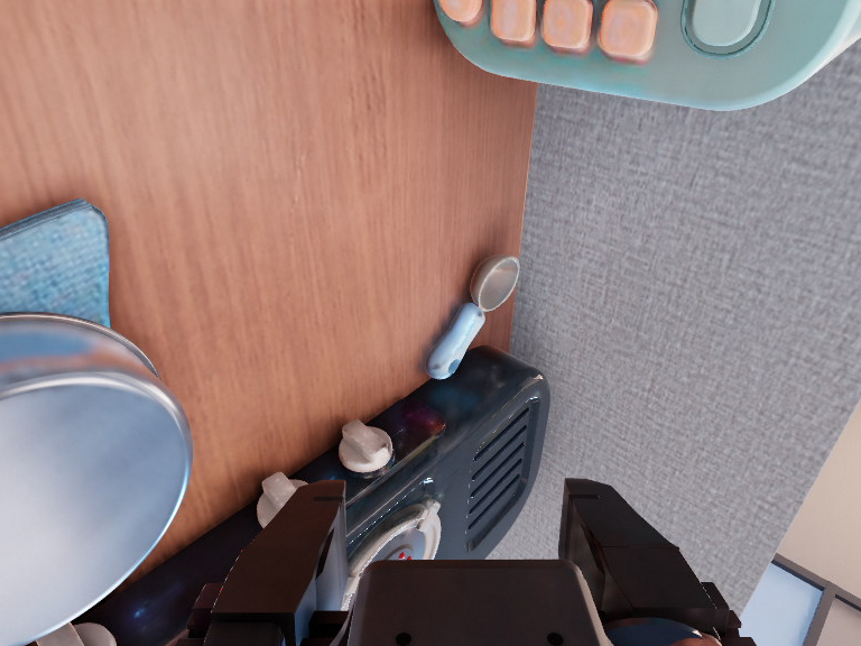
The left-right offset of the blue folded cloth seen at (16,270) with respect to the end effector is 116 mm left.
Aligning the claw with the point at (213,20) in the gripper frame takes 73 mm left and 126 mm up.
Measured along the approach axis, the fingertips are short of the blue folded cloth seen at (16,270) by 26 mm.
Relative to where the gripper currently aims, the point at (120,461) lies 95 mm left and 1 mm up.
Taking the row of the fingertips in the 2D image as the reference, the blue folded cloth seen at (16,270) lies above it.
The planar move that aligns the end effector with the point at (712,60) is 81 mm right and 114 mm up.
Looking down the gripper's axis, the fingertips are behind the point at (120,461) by 23 mm.
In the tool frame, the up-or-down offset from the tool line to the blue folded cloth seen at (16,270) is 56 mm up.
